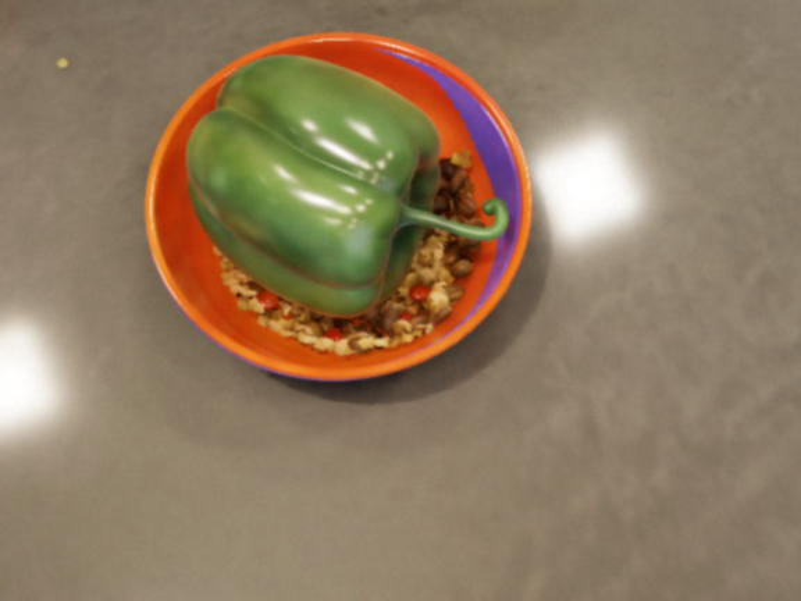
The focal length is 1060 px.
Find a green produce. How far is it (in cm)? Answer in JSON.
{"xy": [298, 195], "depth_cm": 33.9}
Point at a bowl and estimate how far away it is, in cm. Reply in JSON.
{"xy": [498, 155], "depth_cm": 40.7}
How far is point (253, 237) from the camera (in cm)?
35.2
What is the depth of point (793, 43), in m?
0.48
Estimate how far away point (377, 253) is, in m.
0.35
